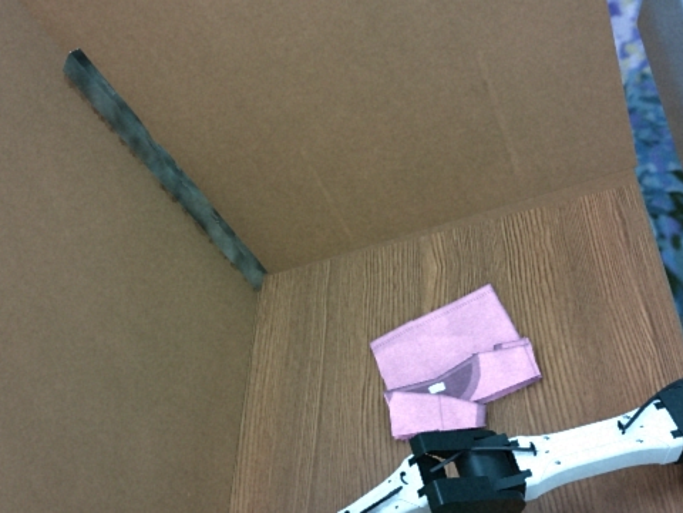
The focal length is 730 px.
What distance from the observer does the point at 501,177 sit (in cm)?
134.6

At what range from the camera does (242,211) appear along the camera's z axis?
1.412 meters

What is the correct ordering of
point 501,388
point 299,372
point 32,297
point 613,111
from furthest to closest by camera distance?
point 299,372
point 613,111
point 501,388
point 32,297

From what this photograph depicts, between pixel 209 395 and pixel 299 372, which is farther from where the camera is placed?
pixel 299 372

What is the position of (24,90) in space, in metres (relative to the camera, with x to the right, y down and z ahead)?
(-0.448, -0.235, 1.036)

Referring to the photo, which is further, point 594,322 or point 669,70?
point 594,322

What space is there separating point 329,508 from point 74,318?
501 millimetres

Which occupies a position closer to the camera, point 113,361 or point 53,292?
point 53,292

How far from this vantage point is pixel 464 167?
1.327m

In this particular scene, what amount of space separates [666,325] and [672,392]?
26.3 cm

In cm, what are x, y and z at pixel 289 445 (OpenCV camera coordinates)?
(-9.1, 33.1, 128.3)

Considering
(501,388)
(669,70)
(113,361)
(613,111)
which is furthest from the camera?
(613,111)

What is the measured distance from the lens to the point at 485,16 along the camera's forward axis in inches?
43.04

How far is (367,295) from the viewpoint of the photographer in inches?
55.65

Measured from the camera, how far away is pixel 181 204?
1330mm

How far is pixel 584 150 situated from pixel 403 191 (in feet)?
1.085

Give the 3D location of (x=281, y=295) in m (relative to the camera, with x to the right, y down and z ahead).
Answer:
(-0.125, 0.081, 1.513)

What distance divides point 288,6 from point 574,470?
0.747m

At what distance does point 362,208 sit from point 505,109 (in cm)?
33.6

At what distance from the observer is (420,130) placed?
126.0 cm

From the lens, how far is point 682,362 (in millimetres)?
1079

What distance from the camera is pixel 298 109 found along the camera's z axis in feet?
4.015

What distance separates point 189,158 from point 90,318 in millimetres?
379
